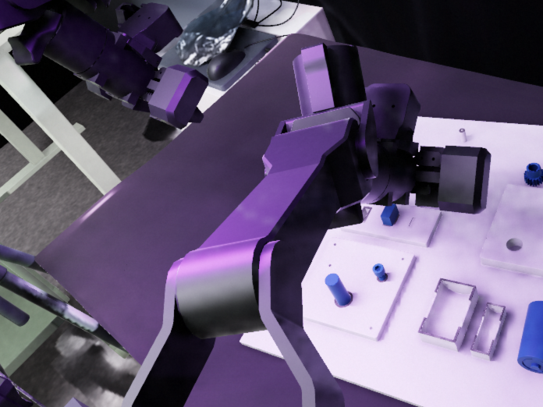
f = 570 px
the crumpled silvery sheet at (x=239, y=5) observed depth (cm) = 154.9
the computer mouse at (x=215, y=70) to the crumpled silvery sheet at (x=239, y=5) dist (cm) = 20.8
estimated depth of the computer mouse at (x=215, y=70) (cm) = 148.2
the large blue cylinder at (x=532, y=346) distance from lens (cm) = 48.6
